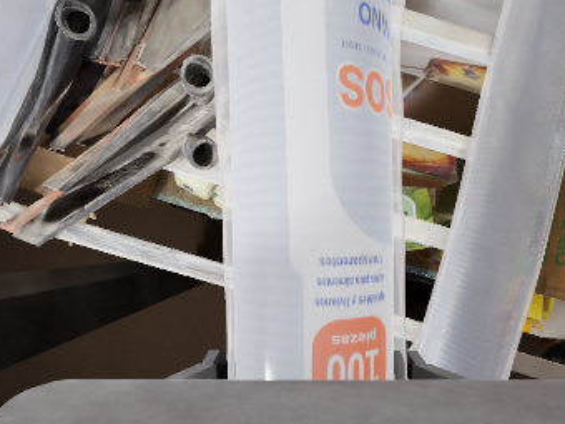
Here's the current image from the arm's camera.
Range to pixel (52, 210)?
38.6 cm.
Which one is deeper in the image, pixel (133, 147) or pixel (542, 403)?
Pixel (133, 147).
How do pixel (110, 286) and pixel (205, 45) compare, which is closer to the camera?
Pixel (205, 45).
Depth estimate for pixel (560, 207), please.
33.2 cm.
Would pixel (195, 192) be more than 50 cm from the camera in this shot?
Yep.
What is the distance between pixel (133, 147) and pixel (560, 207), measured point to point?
37.4 cm.
